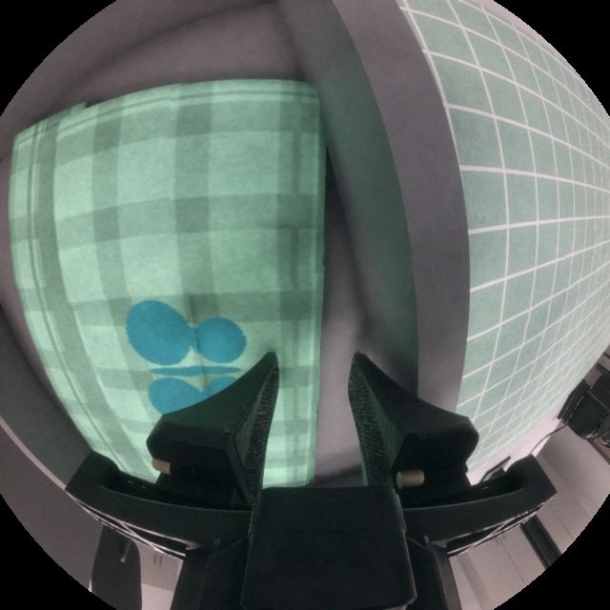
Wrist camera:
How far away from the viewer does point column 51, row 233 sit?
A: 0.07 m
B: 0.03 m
A
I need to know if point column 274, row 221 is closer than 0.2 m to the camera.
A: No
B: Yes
B
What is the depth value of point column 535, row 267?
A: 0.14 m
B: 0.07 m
A
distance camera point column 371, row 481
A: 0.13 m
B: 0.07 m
B
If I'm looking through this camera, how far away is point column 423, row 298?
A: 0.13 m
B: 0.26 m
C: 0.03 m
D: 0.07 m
D
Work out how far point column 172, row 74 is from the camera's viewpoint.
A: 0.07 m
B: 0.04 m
A
